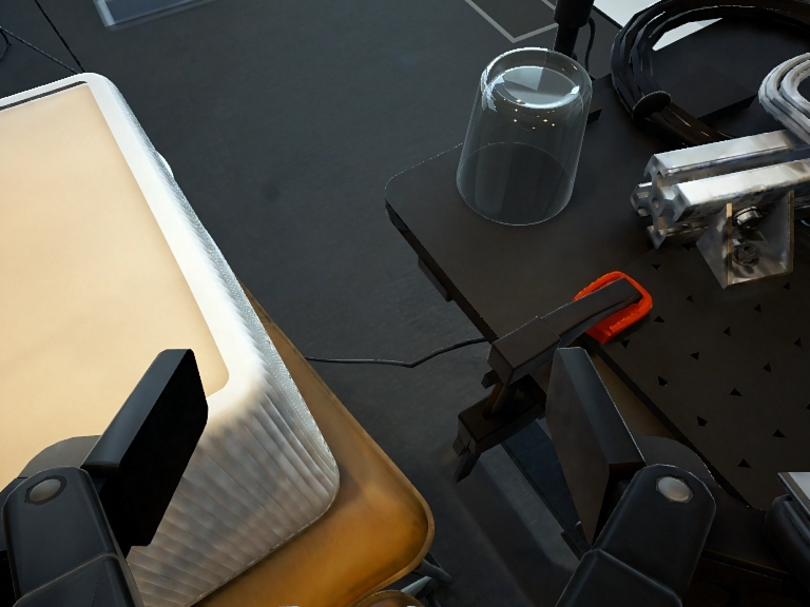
What's the length of the vector from the grey cable coil located at (777, 102) to the drinking glass located at (532, 132)?
15.4 centimetres
Teleop here, how wide is the drinking glass so I can set the jaws?
6.6 centimetres
What's the physical length of the drinking glass?
10.0 centimetres
